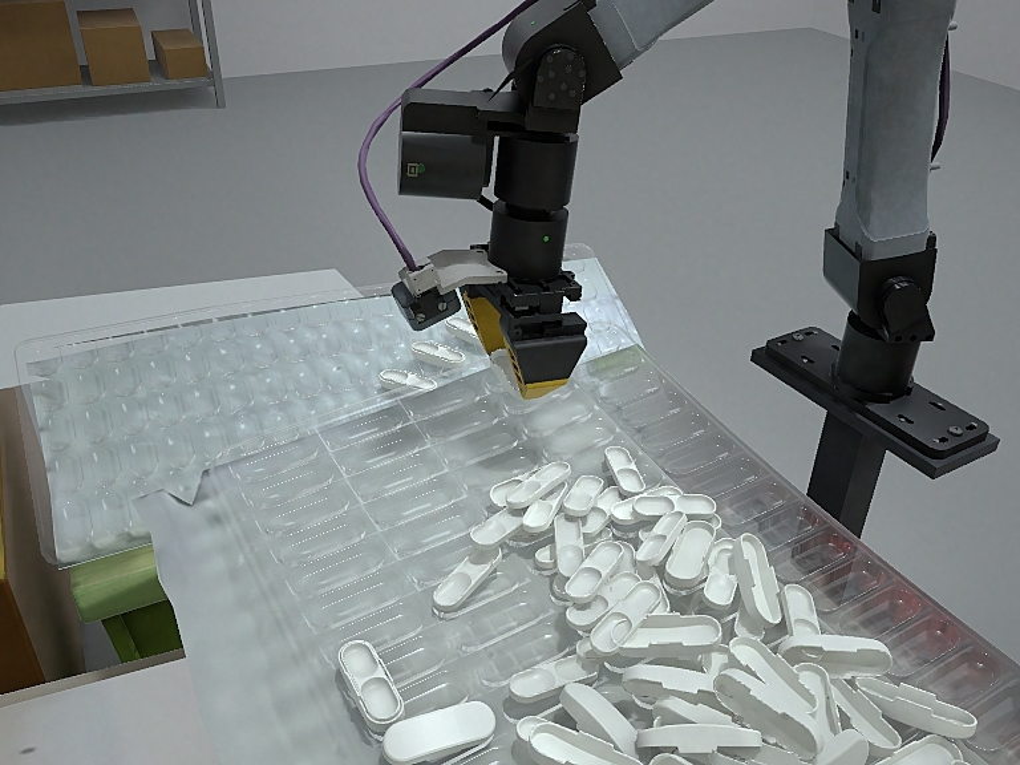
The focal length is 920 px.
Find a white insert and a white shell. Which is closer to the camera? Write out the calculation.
White insert: at (563, 549), depth ≈ 64.6 cm
White shell: at (763, 709), depth ≈ 52.7 cm
Depths: 52.7 < 64.6
Closer to the camera: white shell
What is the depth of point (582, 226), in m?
2.67
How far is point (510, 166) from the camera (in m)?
0.65
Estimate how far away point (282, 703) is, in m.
0.57
